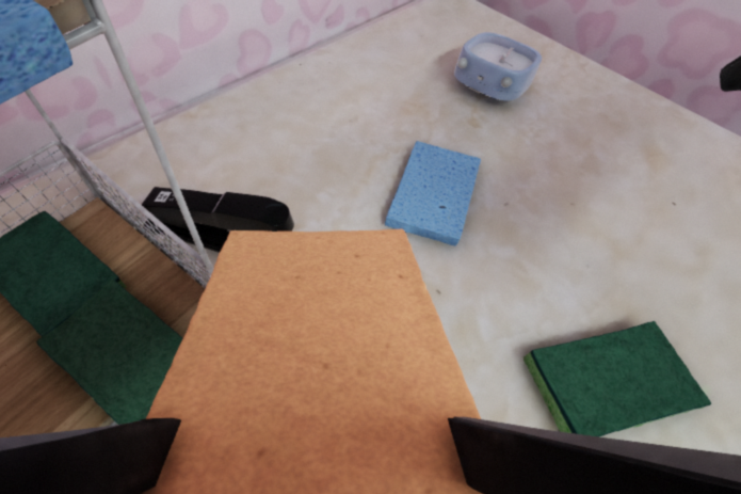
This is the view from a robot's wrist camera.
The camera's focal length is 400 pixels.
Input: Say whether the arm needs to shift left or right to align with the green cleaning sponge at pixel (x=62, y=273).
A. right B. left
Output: B.
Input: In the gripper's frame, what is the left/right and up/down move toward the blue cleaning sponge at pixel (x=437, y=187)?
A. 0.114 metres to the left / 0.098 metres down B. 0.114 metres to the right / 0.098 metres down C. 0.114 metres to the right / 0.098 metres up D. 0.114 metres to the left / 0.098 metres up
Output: C.
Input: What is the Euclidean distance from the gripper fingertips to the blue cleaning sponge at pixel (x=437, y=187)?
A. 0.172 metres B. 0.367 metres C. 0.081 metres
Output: B.
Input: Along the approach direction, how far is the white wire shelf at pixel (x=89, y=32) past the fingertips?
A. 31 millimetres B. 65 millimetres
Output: B.
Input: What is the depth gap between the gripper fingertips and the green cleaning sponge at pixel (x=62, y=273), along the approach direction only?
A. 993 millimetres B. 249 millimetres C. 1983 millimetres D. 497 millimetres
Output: B.
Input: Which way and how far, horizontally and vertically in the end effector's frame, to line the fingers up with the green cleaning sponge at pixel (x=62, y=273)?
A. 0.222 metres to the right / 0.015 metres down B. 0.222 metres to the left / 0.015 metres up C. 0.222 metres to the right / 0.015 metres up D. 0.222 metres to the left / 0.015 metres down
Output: B.
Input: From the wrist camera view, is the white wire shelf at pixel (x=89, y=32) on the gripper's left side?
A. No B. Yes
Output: B.
